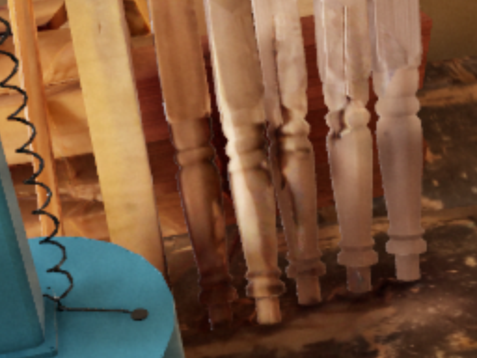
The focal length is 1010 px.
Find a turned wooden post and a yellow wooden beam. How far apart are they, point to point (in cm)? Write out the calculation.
Turned wooden post: at (248, 86), depth ≈ 191.3 cm
Yellow wooden beam: at (123, 137), depth ≈ 191.4 cm
Gap in the image plane ≈ 25.5 cm
Depth gap = 191.4 − 191.3 = 0.1 cm
Distance = √(gap in the image plane² + depth gap²) = √(25.5² + 0.1²) = 25.5 cm
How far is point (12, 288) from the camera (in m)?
1.488
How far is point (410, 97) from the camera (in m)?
1.929
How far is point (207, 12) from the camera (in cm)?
193.5
